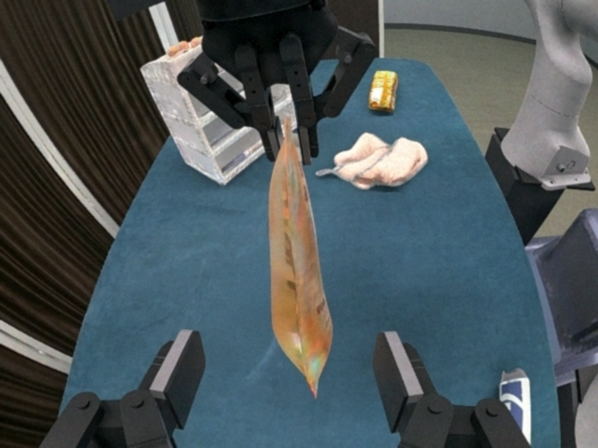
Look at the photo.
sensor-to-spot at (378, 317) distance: 0.345 metres
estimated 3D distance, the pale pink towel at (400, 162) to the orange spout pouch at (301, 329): 0.374 metres
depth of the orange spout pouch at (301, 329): 0.170 metres
